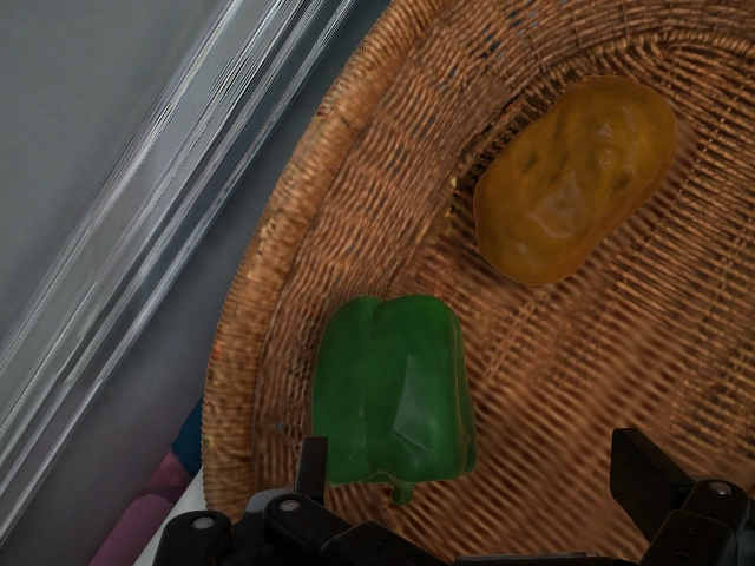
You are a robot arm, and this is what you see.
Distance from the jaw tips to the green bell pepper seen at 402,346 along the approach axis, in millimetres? Depth-wise, along the approach, the green bell pepper seen at 402,346 lies in front of the fingers by 45 mm.
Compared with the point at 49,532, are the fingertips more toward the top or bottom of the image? The fingertips are closer to the top edge than the point at 49,532.
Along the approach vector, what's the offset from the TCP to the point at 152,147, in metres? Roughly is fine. The approach-axis offset between the TCP and the point at 152,147 is 0.27 m.
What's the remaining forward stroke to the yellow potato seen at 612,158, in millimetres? In the gripper's forward direction, the gap from the tips to the yellow potato seen at 612,158 measures 43 mm.
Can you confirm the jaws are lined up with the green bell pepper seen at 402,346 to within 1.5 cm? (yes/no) no
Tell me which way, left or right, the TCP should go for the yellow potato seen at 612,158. Relative to the gripper, the yellow potato seen at 612,158 is on the right.
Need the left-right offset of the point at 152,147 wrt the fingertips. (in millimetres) The side offset from the fingertips to the point at 152,147 works out to 178 mm left.
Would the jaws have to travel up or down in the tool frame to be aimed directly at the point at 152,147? For pointing at the point at 152,147, the required vertical shift in the gripper's own frame is up.
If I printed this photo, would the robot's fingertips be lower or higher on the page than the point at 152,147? In the photo, the robot's fingertips appear lower than the point at 152,147.
